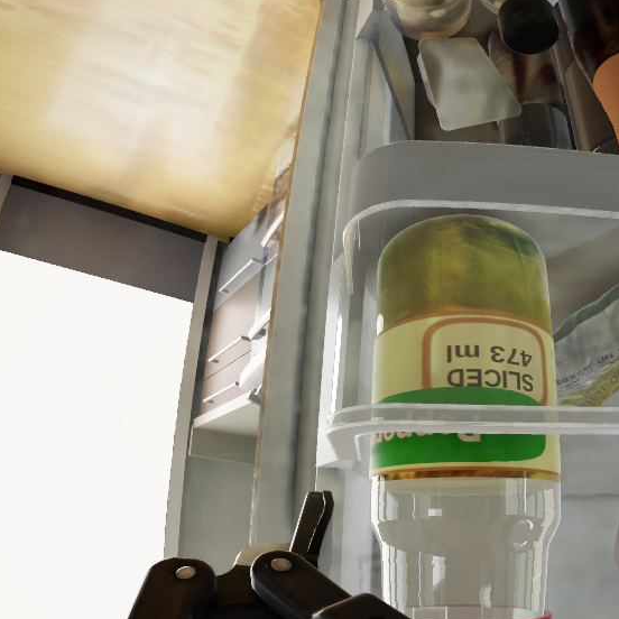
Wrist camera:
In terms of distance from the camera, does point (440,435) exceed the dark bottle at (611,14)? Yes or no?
no
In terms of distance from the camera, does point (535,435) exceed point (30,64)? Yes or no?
no
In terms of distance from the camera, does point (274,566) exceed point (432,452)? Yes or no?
no
